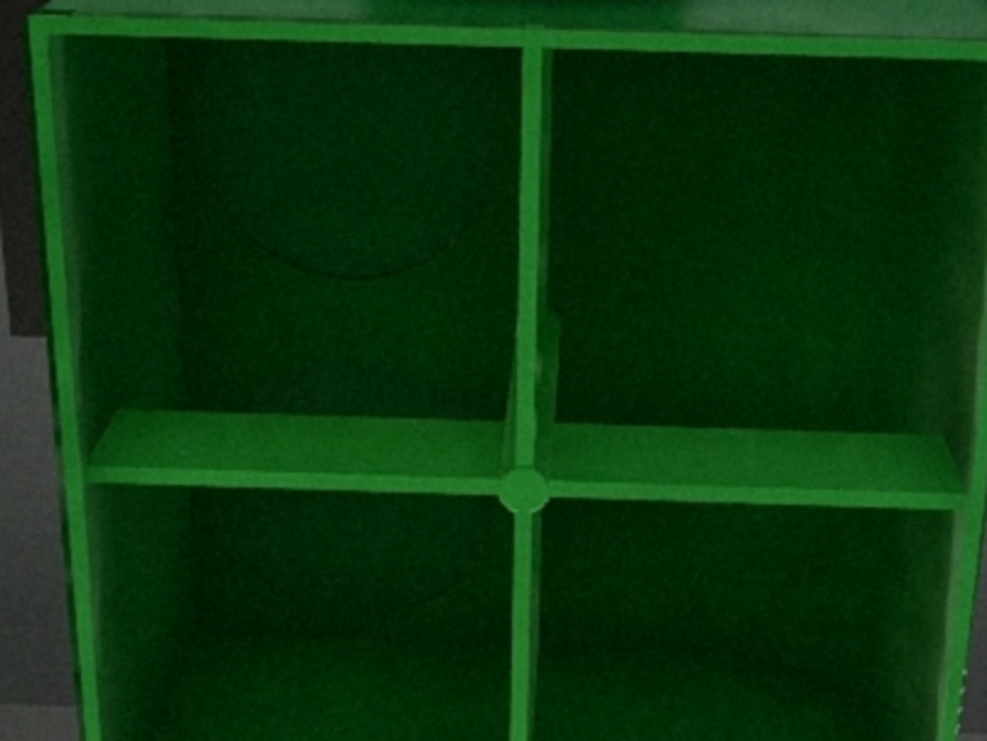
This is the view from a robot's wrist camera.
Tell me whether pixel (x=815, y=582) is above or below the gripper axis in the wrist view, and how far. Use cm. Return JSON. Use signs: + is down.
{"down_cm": 1}
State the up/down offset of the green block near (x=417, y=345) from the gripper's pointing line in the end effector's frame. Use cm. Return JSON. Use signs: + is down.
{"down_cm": -1}
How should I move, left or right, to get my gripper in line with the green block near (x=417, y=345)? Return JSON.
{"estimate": "left"}
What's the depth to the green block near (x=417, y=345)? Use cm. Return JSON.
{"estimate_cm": 17}
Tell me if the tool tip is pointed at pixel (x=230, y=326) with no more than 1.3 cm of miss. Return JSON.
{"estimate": false}
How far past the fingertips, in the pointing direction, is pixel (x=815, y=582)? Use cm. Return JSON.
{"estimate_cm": 2}
